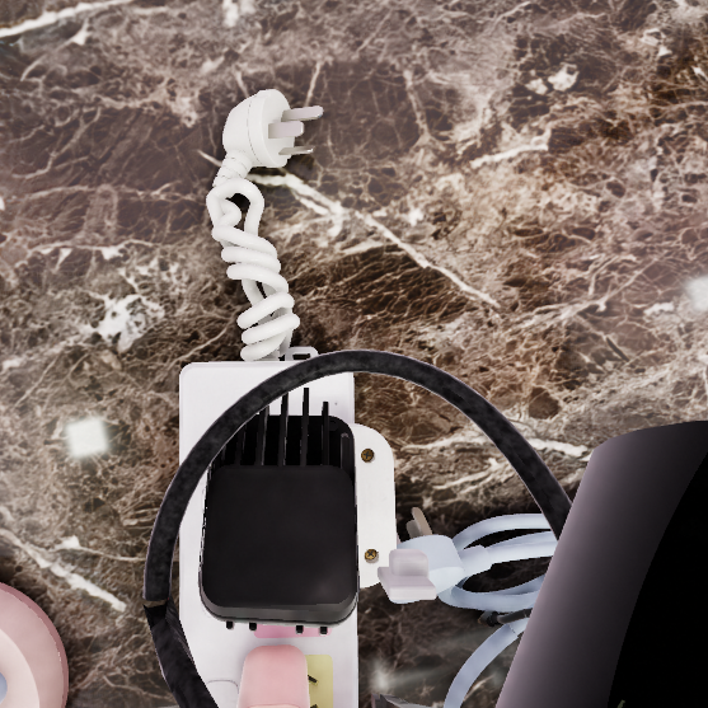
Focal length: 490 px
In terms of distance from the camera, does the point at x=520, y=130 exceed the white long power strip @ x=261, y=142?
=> Yes
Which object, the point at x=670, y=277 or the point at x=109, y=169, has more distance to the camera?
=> The point at x=670, y=277
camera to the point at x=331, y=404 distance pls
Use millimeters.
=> 214 millimeters
